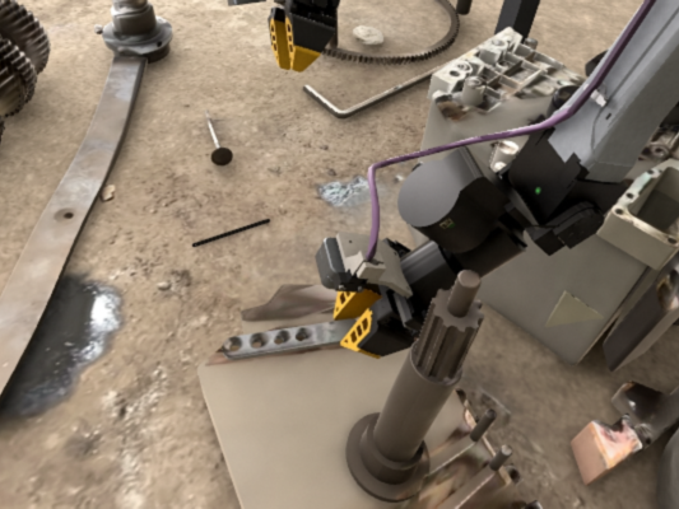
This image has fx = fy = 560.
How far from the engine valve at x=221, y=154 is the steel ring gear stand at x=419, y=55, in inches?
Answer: 20.3
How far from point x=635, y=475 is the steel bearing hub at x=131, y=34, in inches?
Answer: 42.5
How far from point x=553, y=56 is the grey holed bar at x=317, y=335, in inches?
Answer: 39.1
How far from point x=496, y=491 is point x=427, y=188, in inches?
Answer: 12.9
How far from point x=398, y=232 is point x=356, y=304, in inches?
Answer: 12.8
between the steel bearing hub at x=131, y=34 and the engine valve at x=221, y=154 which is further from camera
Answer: steel bearing hub
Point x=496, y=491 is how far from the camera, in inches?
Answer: 22.2
